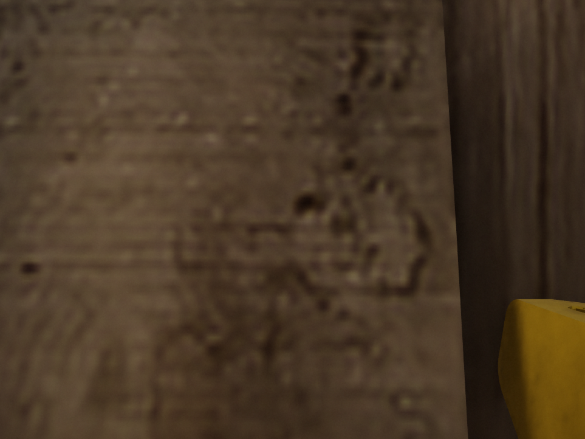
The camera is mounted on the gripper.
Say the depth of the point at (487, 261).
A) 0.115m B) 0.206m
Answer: A
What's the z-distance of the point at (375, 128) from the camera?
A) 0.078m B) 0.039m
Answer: A
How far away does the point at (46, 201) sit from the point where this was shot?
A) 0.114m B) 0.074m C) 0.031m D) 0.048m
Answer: B
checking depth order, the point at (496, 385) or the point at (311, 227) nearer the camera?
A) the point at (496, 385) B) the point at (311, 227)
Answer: B
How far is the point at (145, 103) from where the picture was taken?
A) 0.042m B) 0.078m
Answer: B
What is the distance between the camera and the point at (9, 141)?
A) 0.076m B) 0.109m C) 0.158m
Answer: A
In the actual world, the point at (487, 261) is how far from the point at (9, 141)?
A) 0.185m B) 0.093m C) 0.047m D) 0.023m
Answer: B
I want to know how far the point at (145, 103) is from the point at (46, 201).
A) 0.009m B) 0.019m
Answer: B
